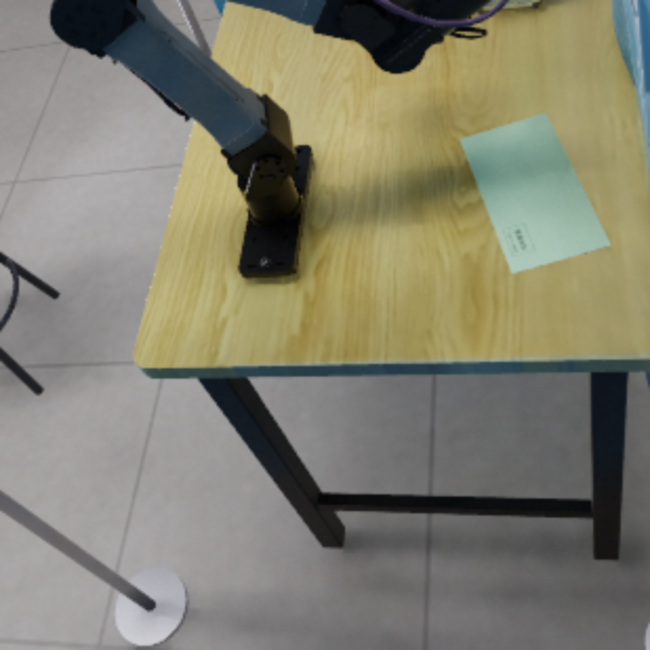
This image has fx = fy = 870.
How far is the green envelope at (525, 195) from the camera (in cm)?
99.0
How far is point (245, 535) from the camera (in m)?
1.650
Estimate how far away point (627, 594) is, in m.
1.415
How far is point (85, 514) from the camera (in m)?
1.768
